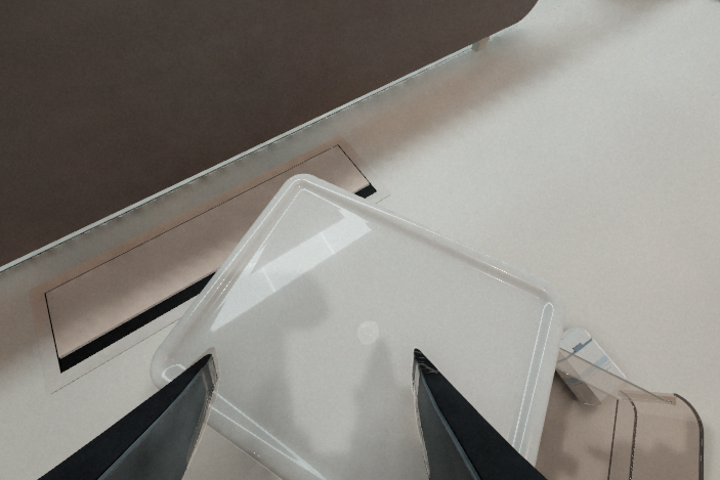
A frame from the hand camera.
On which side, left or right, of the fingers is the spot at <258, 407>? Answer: left
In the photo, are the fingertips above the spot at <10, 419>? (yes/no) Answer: yes
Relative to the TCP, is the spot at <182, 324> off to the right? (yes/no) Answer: no
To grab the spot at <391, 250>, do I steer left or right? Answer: right
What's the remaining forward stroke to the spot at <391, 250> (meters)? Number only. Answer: 0.059
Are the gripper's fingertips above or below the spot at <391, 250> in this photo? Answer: below
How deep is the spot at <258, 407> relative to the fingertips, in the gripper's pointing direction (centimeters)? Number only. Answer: 1.0
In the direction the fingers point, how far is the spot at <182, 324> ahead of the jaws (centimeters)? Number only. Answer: 3.3
